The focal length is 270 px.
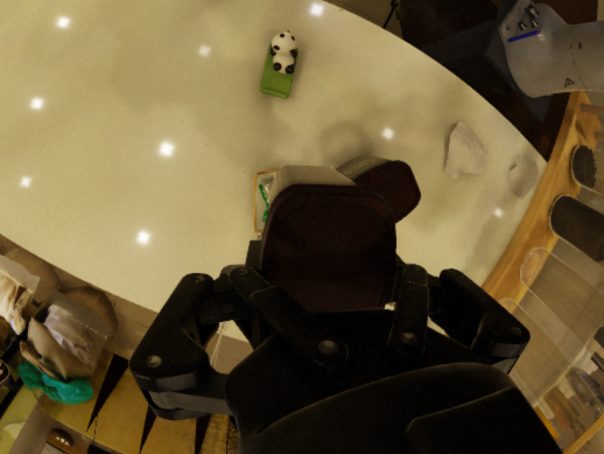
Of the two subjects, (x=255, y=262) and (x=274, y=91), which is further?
(x=274, y=91)

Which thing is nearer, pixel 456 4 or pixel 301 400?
pixel 301 400

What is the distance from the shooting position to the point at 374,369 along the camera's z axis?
7.1 centimetres

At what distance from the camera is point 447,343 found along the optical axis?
79mm

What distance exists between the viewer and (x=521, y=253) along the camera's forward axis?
0.456 m

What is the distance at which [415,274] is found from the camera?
119 mm

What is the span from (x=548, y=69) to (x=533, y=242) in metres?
0.354

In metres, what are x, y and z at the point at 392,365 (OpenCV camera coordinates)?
(0.027, 0.041, 0.072)

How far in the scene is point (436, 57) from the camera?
0.589m

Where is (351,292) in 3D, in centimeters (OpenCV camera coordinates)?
(2.6, 3.3, 13.7)

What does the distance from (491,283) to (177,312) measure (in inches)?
23.86

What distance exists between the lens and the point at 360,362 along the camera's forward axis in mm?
73

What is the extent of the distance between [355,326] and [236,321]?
57mm

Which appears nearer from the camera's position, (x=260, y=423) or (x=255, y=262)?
(x=260, y=423)

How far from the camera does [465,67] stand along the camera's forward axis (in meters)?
0.496

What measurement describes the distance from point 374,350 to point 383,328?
0.012m

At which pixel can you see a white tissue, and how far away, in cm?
(462, 138), 37.5 cm

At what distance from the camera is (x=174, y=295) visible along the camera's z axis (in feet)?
0.312
